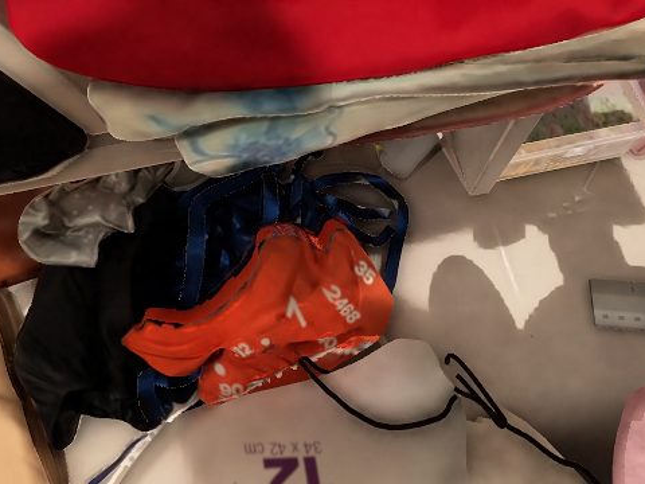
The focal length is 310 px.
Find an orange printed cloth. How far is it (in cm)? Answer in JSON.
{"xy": [234, 351], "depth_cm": 19.4}
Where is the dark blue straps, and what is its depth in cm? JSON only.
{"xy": [217, 248], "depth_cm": 23.6}
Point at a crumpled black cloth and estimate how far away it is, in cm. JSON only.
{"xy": [131, 269], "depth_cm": 21.8}
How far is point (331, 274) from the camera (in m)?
0.197
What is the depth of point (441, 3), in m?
0.082
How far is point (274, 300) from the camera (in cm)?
19.2
